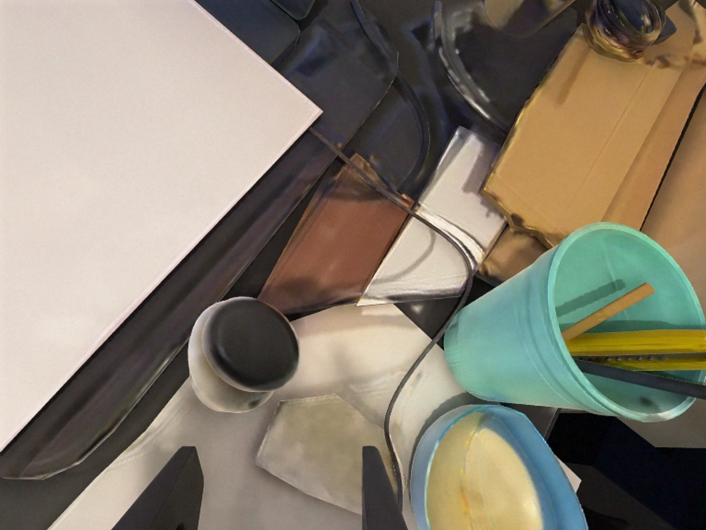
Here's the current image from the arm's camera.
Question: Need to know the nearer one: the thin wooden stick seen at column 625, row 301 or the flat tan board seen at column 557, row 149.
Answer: the thin wooden stick

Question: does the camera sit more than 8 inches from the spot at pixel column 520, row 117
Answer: yes

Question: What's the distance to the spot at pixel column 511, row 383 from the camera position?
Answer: about 9.9 inches

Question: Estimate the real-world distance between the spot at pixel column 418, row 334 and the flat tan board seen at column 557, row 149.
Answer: about 6.3 inches

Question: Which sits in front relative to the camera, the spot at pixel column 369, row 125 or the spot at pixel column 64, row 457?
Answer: the spot at pixel column 64, row 457

